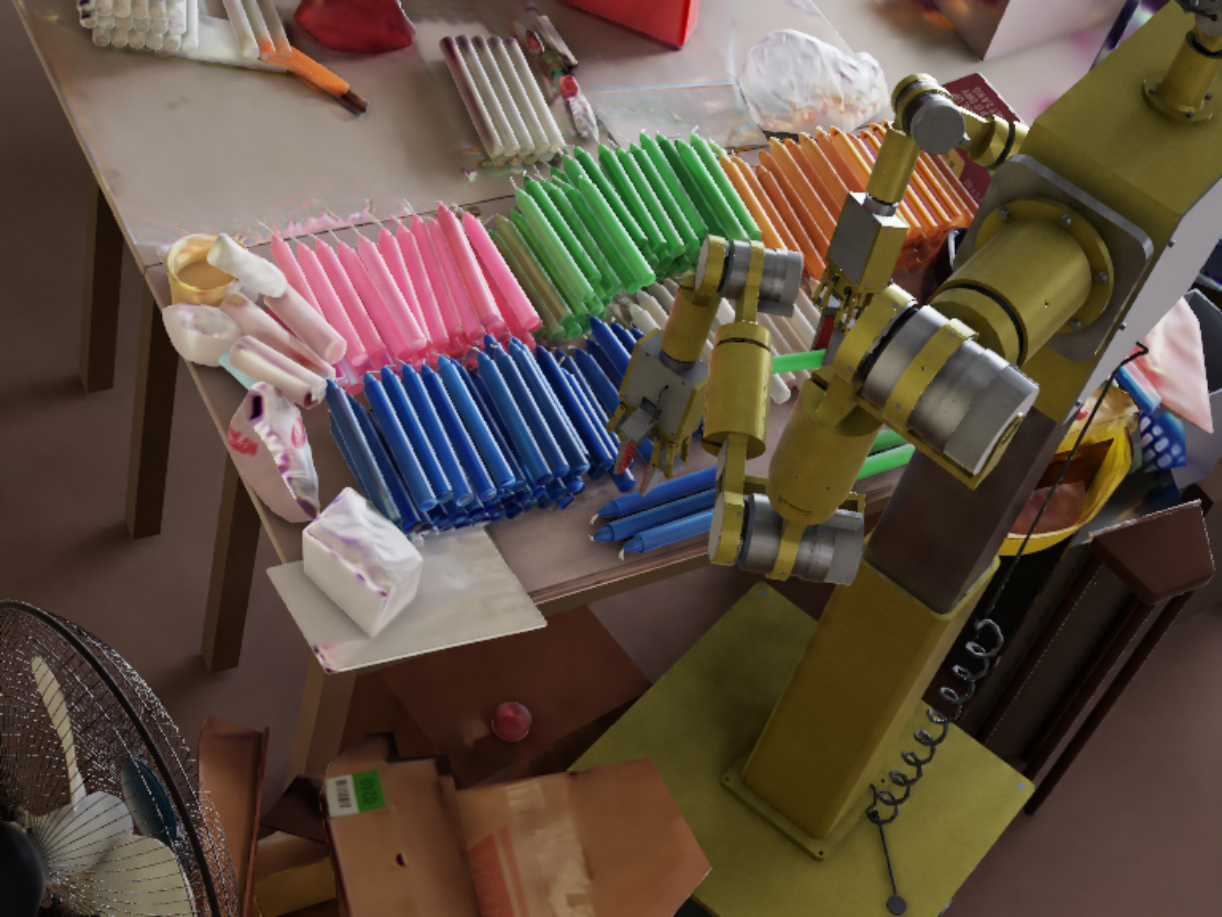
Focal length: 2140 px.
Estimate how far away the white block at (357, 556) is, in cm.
241.8
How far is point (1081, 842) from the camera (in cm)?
335.4
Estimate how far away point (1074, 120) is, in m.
1.98
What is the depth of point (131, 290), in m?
3.66
